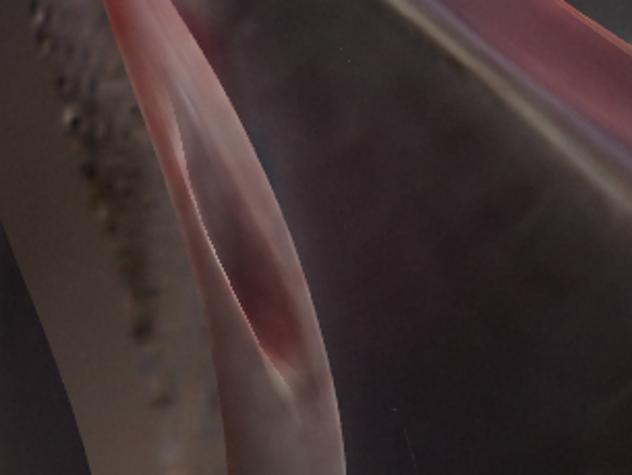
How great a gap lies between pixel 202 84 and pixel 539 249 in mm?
293

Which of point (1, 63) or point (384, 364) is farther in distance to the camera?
point (384, 364)

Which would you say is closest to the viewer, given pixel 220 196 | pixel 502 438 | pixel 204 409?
pixel 204 409

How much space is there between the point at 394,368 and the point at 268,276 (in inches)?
11.64

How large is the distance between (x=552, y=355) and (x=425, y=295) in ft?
0.125

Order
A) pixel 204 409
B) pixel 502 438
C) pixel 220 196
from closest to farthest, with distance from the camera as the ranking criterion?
pixel 204 409 < pixel 220 196 < pixel 502 438

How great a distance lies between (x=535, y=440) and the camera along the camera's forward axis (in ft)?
1.320

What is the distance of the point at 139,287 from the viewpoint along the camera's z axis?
0.308 feet

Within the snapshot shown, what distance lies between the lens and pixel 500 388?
1.338ft

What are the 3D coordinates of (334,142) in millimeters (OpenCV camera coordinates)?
(5, -28, 432)

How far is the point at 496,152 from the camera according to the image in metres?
0.425

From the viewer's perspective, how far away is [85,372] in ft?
0.309

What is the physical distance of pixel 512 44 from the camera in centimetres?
45.6

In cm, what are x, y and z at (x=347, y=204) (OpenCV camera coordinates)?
(0.9, -0.9, 42.7)

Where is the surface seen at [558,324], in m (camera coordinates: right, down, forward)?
(0.066, 0.024, 0.410)

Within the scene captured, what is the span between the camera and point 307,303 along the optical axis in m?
0.131

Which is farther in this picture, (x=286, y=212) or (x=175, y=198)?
(x=286, y=212)

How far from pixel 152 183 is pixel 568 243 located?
32.8cm

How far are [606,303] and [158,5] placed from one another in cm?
29.8

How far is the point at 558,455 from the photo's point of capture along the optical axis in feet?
1.312

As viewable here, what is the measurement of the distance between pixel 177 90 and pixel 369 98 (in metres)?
0.324

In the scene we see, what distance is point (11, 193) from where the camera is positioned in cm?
10.0

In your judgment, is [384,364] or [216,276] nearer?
[216,276]
